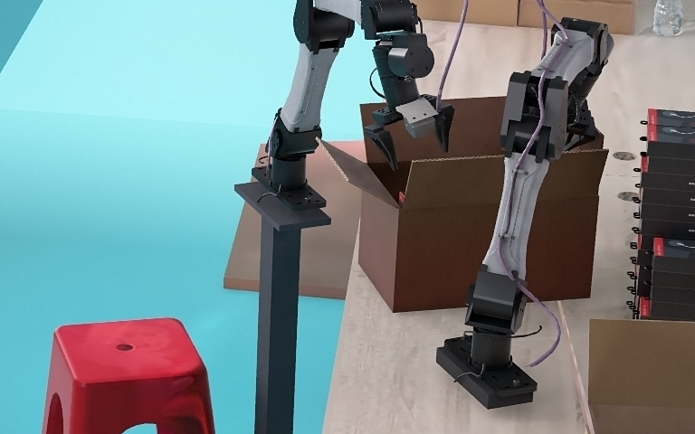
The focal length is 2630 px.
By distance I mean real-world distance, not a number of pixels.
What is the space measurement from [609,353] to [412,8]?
944mm

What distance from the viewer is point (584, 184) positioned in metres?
4.438

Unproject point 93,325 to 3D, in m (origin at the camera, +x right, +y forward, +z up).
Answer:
(-0.481, 4.992, -0.207)

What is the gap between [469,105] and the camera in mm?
4629

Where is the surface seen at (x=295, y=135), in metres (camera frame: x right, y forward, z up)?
(-0.094, 4.732, 0.147)

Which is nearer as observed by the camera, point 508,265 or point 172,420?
point 508,265

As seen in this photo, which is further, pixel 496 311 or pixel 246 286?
pixel 246 286

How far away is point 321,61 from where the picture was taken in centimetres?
463.3

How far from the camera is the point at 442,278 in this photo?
4.444m

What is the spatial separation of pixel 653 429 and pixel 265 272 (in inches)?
54.63

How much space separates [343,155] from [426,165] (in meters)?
0.226

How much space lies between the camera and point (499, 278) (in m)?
4.122

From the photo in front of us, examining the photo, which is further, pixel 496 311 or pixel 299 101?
pixel 299 101

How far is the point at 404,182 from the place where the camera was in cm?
459.1

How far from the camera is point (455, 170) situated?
433.8 centimetres

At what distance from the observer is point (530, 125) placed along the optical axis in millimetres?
4143

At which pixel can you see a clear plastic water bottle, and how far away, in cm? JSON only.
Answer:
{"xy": [665, 16], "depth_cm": 587.5}

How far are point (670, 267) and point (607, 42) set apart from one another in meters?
0.424

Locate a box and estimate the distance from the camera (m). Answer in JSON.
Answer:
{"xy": [664, 114], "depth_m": 4.369}
